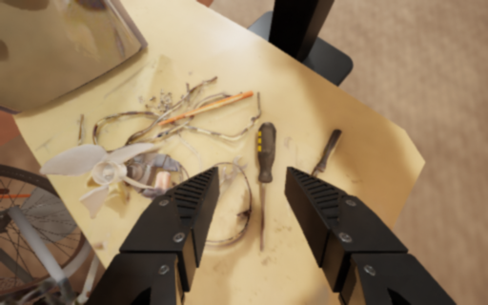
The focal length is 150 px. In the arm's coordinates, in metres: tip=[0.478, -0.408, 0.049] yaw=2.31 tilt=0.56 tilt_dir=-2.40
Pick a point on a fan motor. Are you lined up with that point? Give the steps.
Fan motor: at (93, 160)
Where the gripper would land: (248, 182)
Offset right in the image ≈ -0.191 m
Offset up in the image ≈ 0.023 m
Image right, in the arm's axes = (cos(yaw), sin(yaw)) = (cos(2.31), sin(2.31)) = (-0.674, 0.739)
Image up, in the arm's axes = (-sin(yaw), cos(yaw)) = (-0.739, -0.674)
Move = offset right · image right + offset up · image up = -0.191 · (-0.674, 0.739) + 0.023 · (-0.739, -0.674) = (0.112, -0.157) m
Goal = tip + move = (0.478, -0.408) + (0.112, -0.157) = (0.590, -0.565) m
Length of the move = √(0.112² + (-0.157)²) = 0.193 m
Lined up (within 0.02 m)? 0.193 ≥ 0.02, so no
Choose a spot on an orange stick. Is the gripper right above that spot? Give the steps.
Orange stick: at (216, 105)
Where the gripper would land: (248, 182)
Offset right in the image ≈ -0.056 m
Offset up in the image ≈ 0.133 m
Image right, in the arm's axes = (cos(yaw), sin(yaw)) = (cos(2.31), sin(2.31)) = (-0.674, 0.739)
Image up, in the arm's axes = (-sin(yaw), cos(yaw)) = (-0.739, -0.674)
Move = offset right · image right + offset up · image up = -0.056 · (-0.674, 0.739) + 0.133 · (-0.739, -0.674) = (-0.061, -0.131) m
Goal = tip + move = (0.478, -0.408) + (-0.061, -0.131) = (0.417, -0.539) m
Length of the move = √((-0.061)² + (-0.131)²) = 0.145 m
Lined up (within 0.02 m)? 0.145 ≥ 0.02, so no
